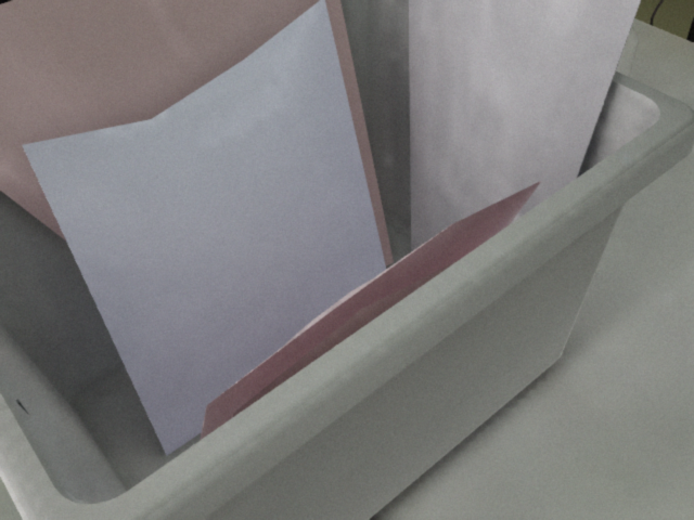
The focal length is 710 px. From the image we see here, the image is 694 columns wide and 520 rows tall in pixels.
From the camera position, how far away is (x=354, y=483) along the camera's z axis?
0.433 m

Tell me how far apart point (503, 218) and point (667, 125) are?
0.110 meters

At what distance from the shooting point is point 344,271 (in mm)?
569

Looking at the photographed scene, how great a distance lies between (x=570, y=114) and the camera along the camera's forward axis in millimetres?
456

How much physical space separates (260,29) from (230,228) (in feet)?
0.449

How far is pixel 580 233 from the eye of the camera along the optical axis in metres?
0.383

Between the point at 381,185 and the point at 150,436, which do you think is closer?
the point at 150,436

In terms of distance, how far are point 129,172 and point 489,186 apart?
9.97 inches

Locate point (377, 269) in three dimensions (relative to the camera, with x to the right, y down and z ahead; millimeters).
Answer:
(26, 8, 603)

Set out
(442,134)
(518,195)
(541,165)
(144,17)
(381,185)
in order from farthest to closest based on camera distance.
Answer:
(381,185), (442,134), (541,165), (144,17), (518,195)

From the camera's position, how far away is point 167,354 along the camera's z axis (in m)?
0.490

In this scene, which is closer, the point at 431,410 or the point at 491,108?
the point at 431,410

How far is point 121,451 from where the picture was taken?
0.547 metres

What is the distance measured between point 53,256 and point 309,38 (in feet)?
0.762

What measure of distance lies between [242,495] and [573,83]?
0.313m

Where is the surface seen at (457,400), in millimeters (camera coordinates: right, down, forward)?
(72, 92, 469)

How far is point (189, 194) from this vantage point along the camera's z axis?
0.451 meters

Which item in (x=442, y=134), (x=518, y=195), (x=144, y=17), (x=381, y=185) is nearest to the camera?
(x=518, y=195)

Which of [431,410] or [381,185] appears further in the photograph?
[381,185]

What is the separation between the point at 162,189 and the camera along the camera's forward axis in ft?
1.444

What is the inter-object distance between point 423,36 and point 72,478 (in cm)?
37.2

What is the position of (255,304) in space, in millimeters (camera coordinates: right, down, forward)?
(-66, 32, 514)

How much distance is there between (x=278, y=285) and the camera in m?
0.522
